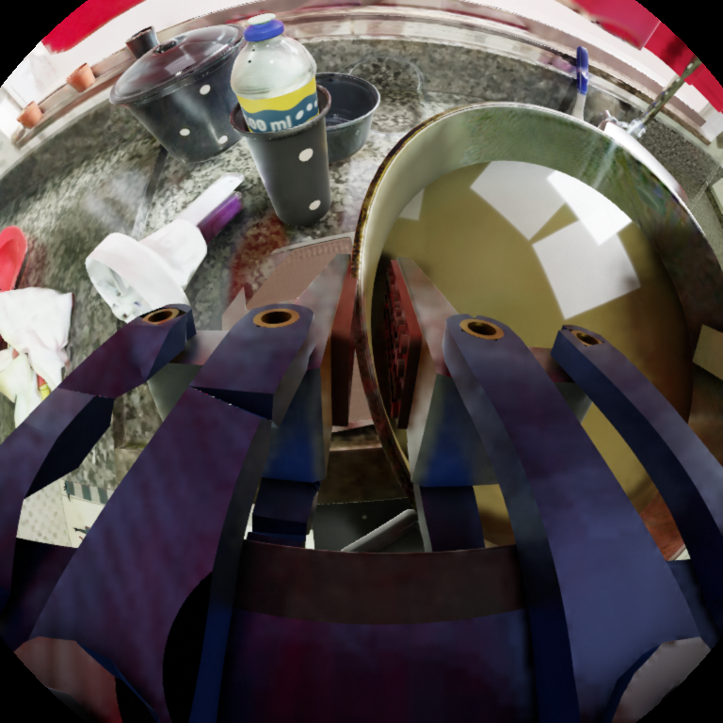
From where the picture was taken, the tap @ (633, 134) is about 29.8 centimetres away.
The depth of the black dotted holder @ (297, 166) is 22.2 centimetres.
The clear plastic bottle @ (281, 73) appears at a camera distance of 13.3 centimetres.
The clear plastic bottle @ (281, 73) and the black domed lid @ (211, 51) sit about 19.2 centimetres from each other.
